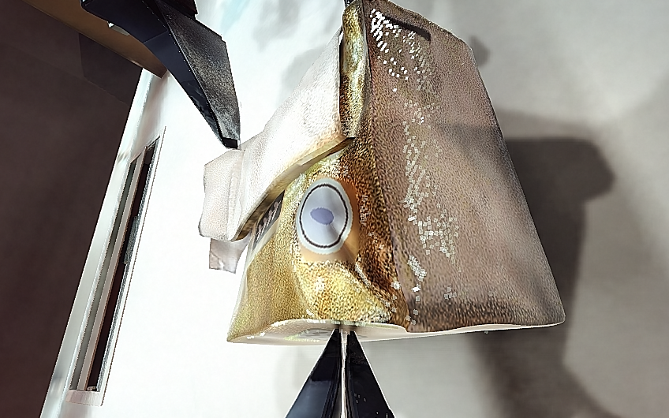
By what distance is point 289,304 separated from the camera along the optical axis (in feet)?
0.30

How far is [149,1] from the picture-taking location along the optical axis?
137mm

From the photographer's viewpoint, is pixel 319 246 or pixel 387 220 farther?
pixel 319 246

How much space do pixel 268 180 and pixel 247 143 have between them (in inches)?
3.63

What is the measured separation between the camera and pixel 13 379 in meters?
0.41

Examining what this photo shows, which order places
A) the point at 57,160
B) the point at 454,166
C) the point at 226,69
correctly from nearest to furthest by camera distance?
the point at 454,166 → the point at 226,69 → the point at 57,160

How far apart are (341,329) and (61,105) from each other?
0.68 m

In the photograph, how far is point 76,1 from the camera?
51.3 centimetres

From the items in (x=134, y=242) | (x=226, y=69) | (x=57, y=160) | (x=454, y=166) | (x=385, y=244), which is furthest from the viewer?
(x=57, y=160)

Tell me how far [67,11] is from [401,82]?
2.273 ft

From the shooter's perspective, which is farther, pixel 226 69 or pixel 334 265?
pixel 226 69

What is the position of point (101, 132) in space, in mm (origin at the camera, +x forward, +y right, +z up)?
(585, -426, 142)

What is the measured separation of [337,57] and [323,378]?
0.09 metres

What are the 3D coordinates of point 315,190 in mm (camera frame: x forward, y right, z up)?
(82, -4, 5)

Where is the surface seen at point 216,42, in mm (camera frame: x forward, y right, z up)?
(176, -66, 95)

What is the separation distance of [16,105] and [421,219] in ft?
2.28

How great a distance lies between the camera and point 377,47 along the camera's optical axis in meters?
0.08

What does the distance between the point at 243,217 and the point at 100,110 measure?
649 mm

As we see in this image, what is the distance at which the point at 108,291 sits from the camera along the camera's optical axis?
44.9cm

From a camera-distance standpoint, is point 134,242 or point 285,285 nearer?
point 285,285

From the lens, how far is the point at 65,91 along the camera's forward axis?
1.839ft

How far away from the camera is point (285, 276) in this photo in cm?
9.2

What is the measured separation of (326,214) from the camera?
0.08 m
